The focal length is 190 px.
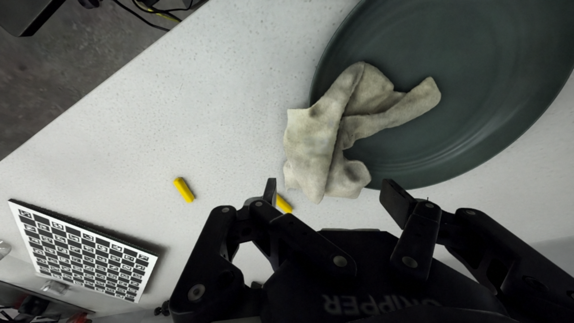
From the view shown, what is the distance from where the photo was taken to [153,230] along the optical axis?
42.9cm

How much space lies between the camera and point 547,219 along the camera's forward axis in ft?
1.18

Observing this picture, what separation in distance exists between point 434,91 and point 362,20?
0.357 ft

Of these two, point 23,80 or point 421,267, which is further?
point 23,80

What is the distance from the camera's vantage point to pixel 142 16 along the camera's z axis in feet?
2.97

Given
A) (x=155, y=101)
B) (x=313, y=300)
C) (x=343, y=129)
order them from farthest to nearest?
(x=155, y=101)
(x=343, y=129)
(x=313, y=300)

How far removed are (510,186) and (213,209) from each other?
1.493 ft

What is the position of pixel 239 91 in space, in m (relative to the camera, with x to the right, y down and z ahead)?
(-0.059, -0.087, 0.239)

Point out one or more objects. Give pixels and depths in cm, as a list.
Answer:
- beige towel [312, 146]: 20.4 cm
- checkerboard calibration board [115, 276]: 52.9 cm

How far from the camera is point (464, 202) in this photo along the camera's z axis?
1.117 ft

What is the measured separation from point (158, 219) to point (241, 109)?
1.050ft

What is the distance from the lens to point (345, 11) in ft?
0.62

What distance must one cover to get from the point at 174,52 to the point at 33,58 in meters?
1.54

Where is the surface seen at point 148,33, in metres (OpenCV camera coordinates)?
(-0.678, -0.628, 0.944)

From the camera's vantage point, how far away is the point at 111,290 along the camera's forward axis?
592mm

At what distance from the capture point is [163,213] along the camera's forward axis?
39.1cm

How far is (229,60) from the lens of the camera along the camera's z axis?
0.718ft

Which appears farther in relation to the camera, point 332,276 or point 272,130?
point 272,130
